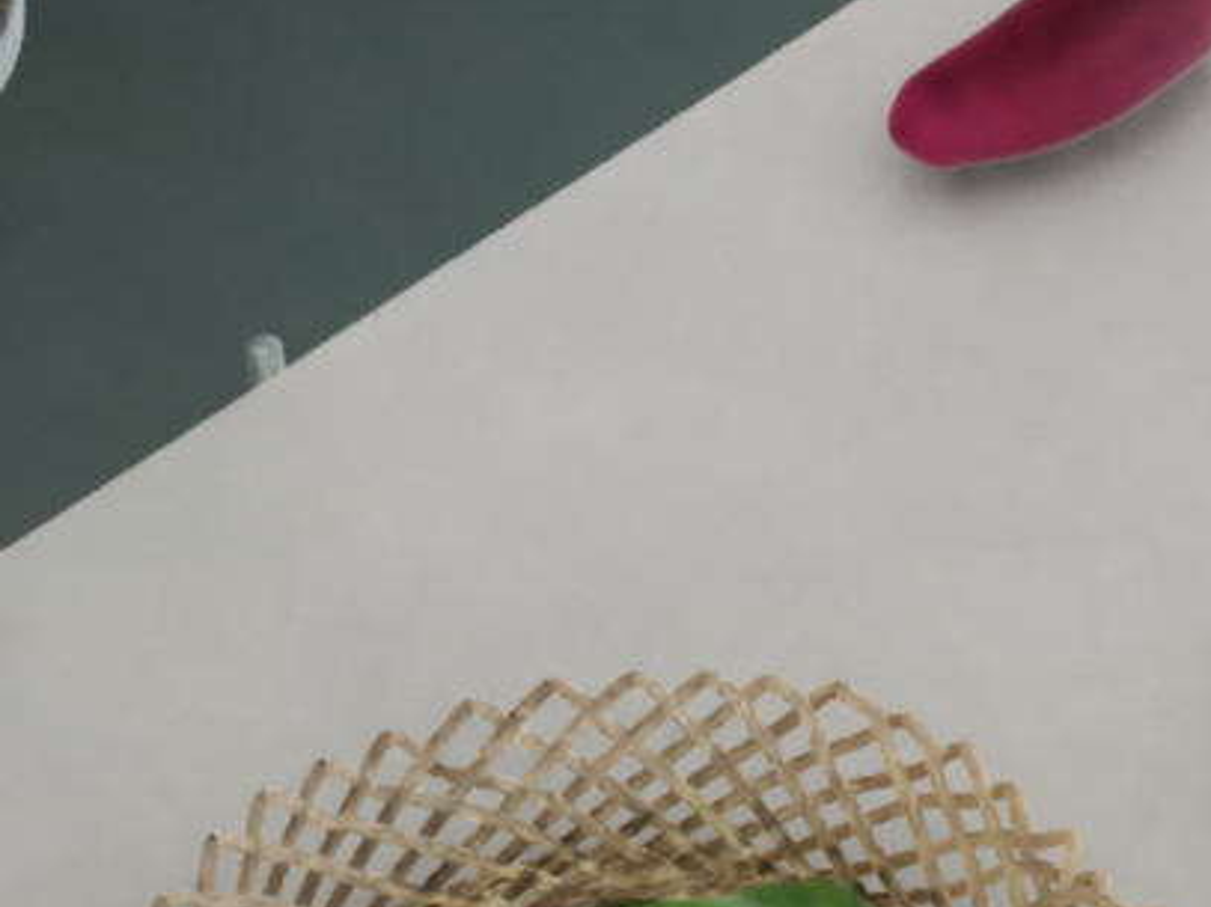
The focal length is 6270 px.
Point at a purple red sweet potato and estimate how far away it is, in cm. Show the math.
Pixel: (1126, 13)
Endpoints: (1020, 0), (1110, 124)
Apparent span = sqrt((1110 - 1020)^2 + (124 - 0)^2) = 153 px
Physical span: about 4.1 cm
Depth = focal length * physical span / apparent span = 6270 * 4.1 / 153 = 168.0 cm
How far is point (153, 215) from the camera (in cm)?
288.7
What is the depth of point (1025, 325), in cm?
162.9
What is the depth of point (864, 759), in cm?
150.1
